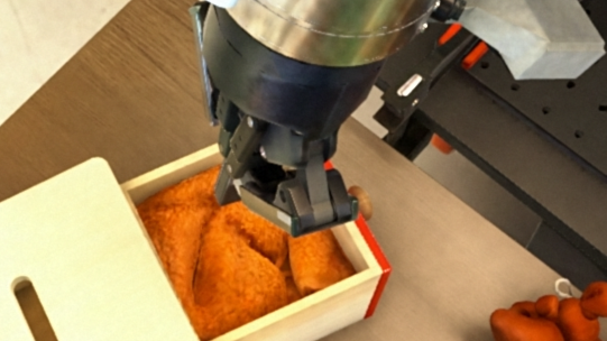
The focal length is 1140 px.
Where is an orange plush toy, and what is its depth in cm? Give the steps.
Position in the image: (540, 339)
Opposite edges: (492, 332), (599, 331)
Span in pixels = sqrt((599 - 492)^2 + (332 - 331)^2) = 107 px
True span ≈ 6.5 cm
Depth = focal length * true span / span in pixels = 1140 * 6.5 / 107 = 69.3 cm
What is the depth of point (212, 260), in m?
0.669
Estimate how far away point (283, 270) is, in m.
0.694
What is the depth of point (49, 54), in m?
1.641
